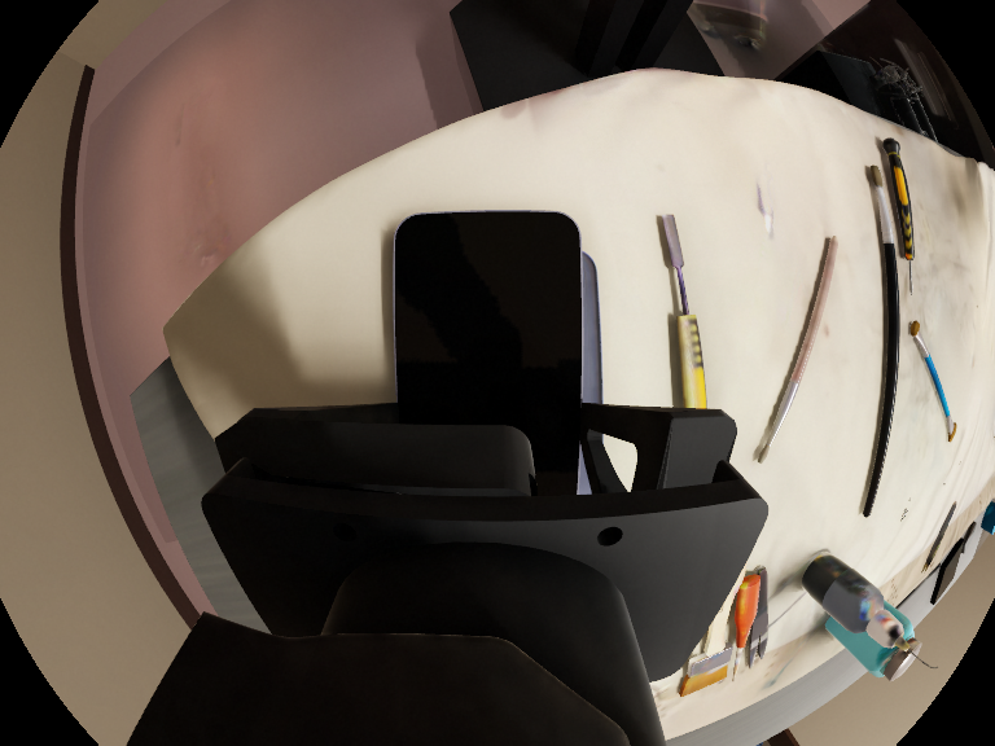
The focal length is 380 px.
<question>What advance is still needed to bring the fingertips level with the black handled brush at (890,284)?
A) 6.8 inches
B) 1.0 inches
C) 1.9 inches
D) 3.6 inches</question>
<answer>B</answer>
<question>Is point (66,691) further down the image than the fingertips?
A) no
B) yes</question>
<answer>B</answer>
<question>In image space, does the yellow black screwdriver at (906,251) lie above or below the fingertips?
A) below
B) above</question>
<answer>B</answer>
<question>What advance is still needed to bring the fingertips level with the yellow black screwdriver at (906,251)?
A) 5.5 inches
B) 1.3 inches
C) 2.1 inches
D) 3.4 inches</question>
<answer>B</answer>
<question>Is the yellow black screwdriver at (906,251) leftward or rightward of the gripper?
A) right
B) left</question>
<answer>A</answer>
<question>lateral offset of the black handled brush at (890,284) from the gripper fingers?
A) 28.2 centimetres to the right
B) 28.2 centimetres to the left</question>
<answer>A</answer>
